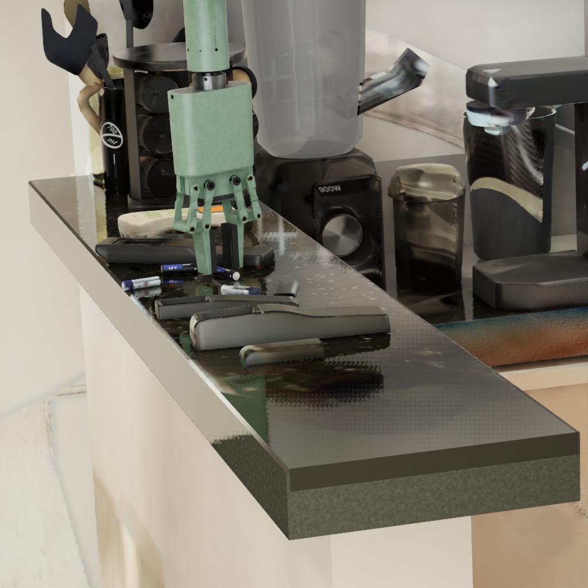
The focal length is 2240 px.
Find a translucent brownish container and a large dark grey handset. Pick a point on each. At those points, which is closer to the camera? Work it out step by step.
Translucent brownish container: pixel (430, 194), depth ≈ 305.9 cm
Large dark grey handset: pixel (235, 329), depth ≈ 222.7 cm
Comparison: 222.7 < 305.9
Closer: large dark grey handset
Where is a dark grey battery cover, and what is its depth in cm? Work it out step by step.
Location: (315, 348)
Edges: (239, 356), (323, 347)
Size in pixels = √((323 - 239)² + (356 - 347)²) = 84 px
True size ≈ 8.3 cm
Distance = focal length · true size / size in pixels = 2240 · 8.3 / 84 = 221.3 cm
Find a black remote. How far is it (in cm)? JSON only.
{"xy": [178, 247], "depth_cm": 259.4}
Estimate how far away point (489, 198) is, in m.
3.215
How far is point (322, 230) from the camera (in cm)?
300.9
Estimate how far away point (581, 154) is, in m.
3.063
